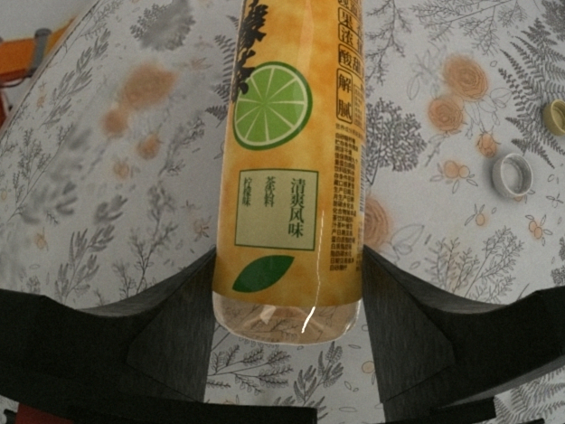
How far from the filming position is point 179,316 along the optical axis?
96 mm

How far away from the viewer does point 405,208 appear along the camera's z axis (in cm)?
21.8

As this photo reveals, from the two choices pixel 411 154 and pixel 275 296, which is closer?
pixel 275 296

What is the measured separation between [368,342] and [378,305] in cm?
11.0

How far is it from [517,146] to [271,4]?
21.7 centimetres

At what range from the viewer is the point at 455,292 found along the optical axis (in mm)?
210

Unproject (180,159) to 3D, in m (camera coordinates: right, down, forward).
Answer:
(-0.074, -0.038, 0.231)

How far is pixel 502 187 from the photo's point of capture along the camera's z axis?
0.204 m

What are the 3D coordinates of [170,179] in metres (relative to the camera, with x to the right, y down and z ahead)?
(-0.081, -0.023, 0.230)

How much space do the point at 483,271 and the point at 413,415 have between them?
0.168 metres

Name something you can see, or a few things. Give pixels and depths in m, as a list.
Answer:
- yellow bottle cap (557, 115): 0.213 m
- white bottle cap (514, 175): 0.212 m

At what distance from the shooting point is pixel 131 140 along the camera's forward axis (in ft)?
0.772

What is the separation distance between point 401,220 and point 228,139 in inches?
5.50

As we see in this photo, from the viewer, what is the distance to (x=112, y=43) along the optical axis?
246 mm

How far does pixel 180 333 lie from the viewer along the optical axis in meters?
0.096

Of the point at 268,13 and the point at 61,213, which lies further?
the point at 61,213

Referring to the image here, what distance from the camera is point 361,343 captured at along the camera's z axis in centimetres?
21.1
